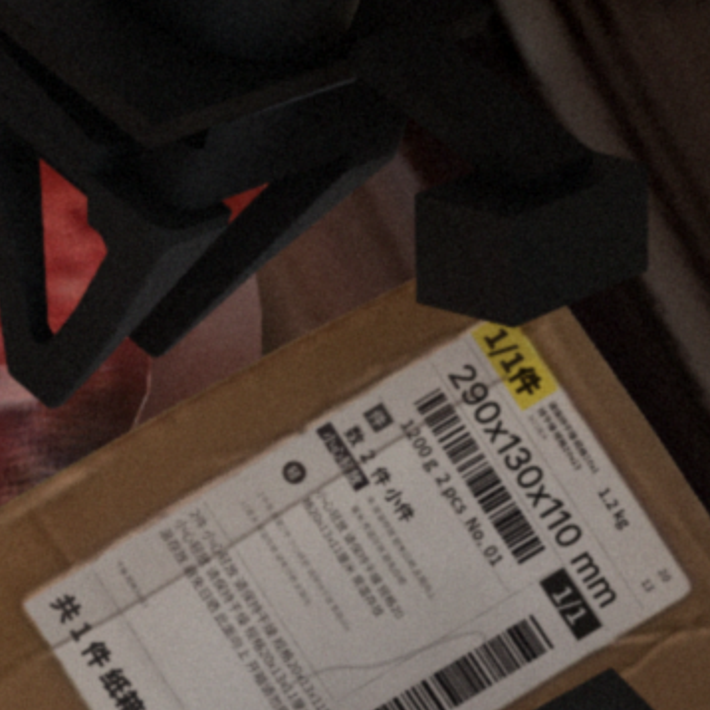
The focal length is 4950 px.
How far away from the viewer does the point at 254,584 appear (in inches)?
41.91

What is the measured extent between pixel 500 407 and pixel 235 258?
7.9cm

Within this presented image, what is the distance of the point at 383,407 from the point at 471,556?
0.038 m

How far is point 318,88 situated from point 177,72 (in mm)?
35

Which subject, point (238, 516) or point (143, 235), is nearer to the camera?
point (143, 235)

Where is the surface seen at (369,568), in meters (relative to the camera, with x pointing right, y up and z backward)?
(0.003, -0.046, -1.069)

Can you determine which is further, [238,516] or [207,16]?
[238,516]

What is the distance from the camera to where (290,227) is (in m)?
1.028

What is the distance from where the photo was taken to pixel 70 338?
1018 mm

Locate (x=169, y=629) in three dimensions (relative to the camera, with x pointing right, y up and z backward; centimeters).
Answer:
(-4.0, -5.9, -105.9)

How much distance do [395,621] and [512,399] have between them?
5.7 cm

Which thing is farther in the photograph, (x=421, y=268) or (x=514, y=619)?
(x=514, y=619)

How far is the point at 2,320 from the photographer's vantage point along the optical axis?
1.032 metres

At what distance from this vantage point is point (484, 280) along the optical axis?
0.942 m

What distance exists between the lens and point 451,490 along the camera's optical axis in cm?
107.6

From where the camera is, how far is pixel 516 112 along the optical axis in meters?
0.960

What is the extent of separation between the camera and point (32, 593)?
105.6 centimetres

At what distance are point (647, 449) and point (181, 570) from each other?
4.22 inches

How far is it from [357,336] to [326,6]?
126 mm

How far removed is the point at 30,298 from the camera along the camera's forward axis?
40.37 inches

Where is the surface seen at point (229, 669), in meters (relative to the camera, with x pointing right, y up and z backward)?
(-0.027, -0.067, -1.059)
